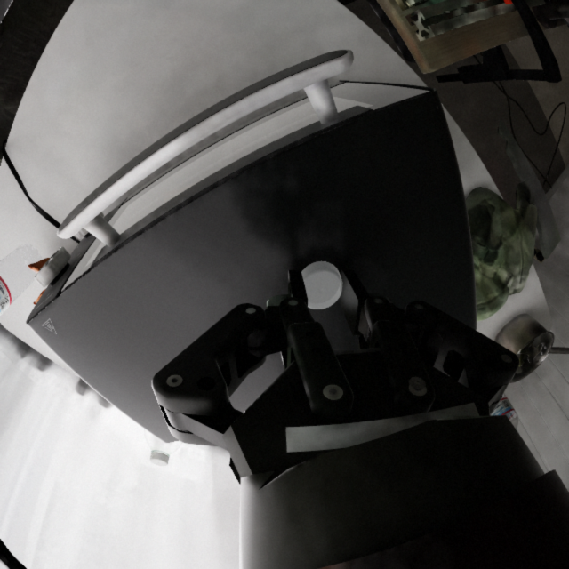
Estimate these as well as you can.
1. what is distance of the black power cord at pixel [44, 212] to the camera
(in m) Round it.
0.28 meters
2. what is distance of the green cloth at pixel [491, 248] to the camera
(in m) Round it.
0.38 meters
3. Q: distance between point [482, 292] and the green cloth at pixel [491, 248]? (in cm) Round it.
7 centimeters
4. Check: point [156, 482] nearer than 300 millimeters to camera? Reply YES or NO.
NO
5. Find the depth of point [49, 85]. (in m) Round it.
0.23 meters
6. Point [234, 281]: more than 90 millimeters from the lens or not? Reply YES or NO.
YES
